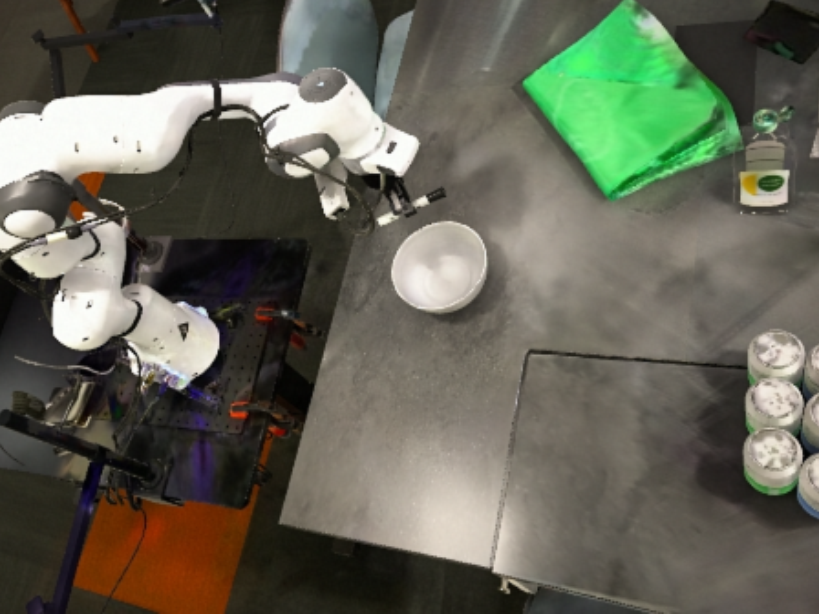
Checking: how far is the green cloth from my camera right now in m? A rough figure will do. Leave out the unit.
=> 1.4
